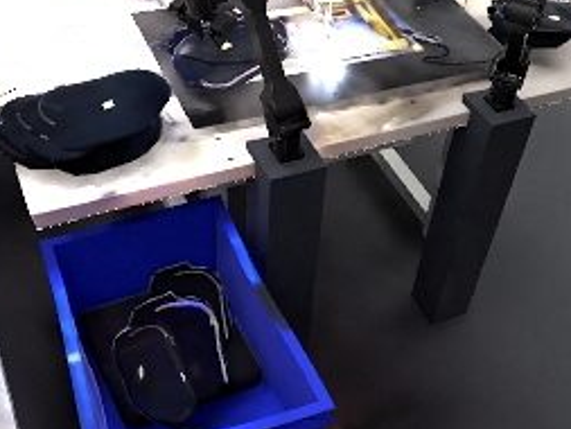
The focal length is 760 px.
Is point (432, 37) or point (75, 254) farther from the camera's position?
point (432, 37)

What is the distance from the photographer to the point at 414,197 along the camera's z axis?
2757 mm

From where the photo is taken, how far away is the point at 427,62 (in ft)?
6.733

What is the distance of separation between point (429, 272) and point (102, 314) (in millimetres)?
1030

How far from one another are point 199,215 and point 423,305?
35.98 inches

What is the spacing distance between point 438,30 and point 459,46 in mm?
89

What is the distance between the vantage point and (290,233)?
6.043 ft

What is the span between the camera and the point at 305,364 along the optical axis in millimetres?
1552

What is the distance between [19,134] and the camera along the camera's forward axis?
1647 millimetres

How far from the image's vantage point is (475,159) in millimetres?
1985

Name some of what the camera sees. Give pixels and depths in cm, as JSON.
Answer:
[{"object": "black panel", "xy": [161, 380], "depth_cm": 173.1}]

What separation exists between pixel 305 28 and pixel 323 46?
3.75 inches

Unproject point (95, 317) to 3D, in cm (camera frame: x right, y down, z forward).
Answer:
(-45.2, 24.8, 186.7)

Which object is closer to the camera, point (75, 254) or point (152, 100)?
point (152, 100)

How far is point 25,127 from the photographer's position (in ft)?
5.438

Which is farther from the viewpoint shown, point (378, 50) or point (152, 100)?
point (378, 50)

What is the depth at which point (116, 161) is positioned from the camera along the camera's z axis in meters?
1.691

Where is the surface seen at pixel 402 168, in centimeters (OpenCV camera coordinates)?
(44.4, -17.7, 286.7)
